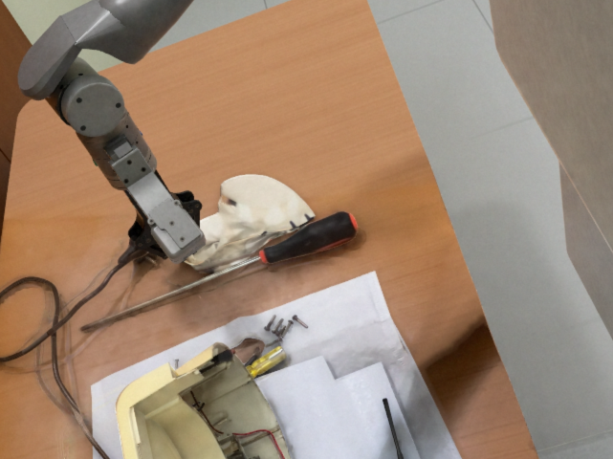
**does the camera sit more than 2000 mm from the small yellow handled screwdriver at x=266, y=361**
No.

**Can you tell how far the dark brown power cord at x=127, y=255 is from the camera?**
About 964 mm.

**Which of the long screwdriver at x=324, y=234 or the spot at x=558, y=230 is the shorter distance from the camera?**
The long screwdriver at x=324, y=234.

**Need depth of the spot at x=65, y=157 from the camera.**
About 1190 mm.

**From where the camera is, is the spot at x=249, y=36 the more distant one compared to the spot at x=126, y=156?**
Yes.

**depth of the spot at x=469, y=456**
About 724 mm.

**Find the distance between the spot at x=595, y=229 and the camera.**
About 455 mm.

**Estimate the distance from the camera to the spot at x=333, y=33.**
About 1191 mm.

